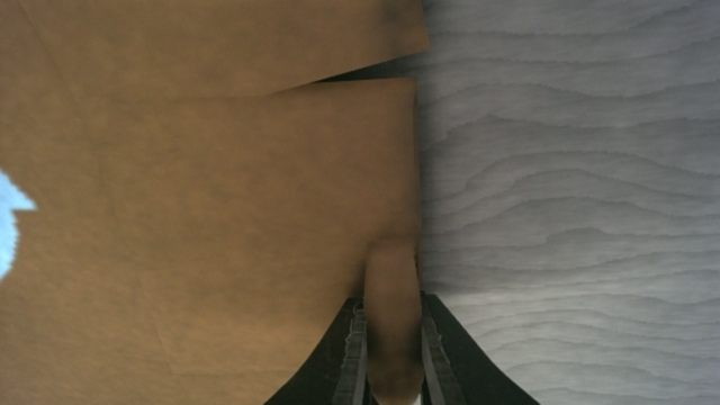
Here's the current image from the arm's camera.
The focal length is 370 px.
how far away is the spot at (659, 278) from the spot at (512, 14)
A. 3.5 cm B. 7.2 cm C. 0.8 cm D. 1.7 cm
B
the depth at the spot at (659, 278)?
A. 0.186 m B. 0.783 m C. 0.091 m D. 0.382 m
C
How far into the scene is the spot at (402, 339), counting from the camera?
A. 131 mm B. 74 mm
B
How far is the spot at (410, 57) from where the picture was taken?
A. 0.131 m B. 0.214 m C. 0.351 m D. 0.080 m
D
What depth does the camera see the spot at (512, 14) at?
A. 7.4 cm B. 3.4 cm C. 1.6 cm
A
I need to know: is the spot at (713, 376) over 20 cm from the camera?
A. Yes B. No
B
